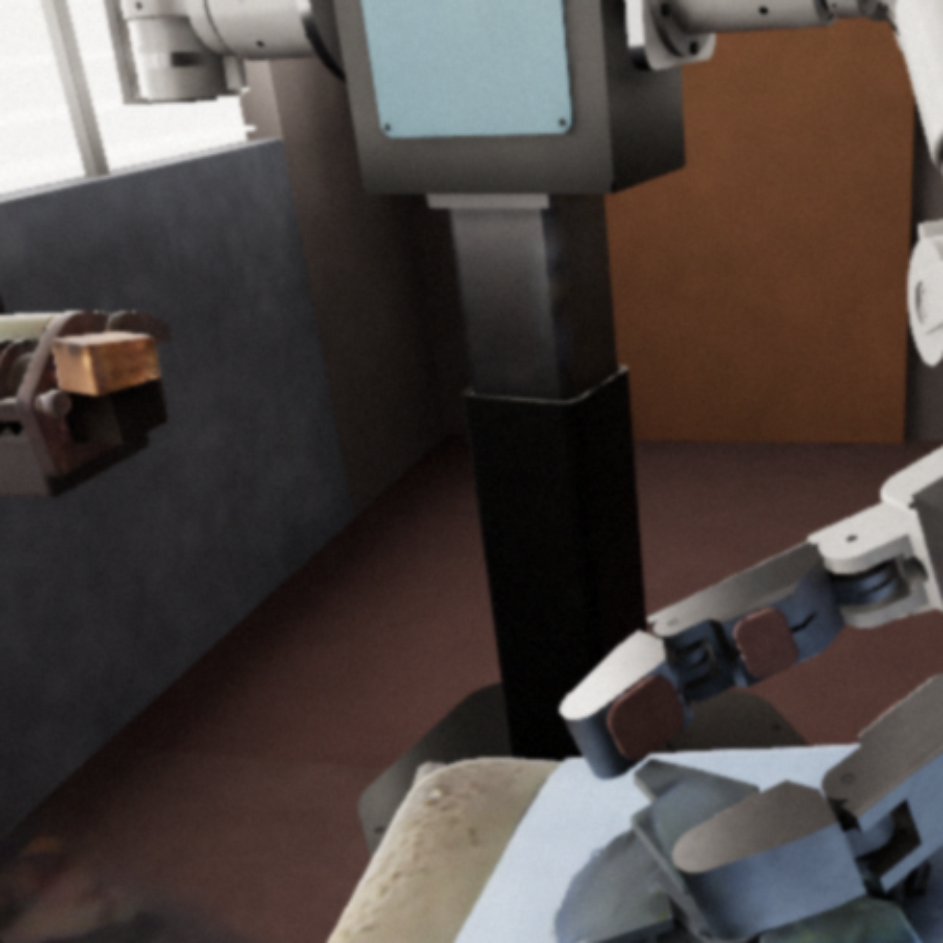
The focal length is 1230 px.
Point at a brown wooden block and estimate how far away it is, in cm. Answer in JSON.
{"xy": [99, 359], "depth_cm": 67.2}
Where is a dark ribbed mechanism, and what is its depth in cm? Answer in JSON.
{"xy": [1, 376], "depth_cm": 69.5}
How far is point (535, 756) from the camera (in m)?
1.500
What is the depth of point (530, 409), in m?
1.279
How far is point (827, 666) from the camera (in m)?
2.288
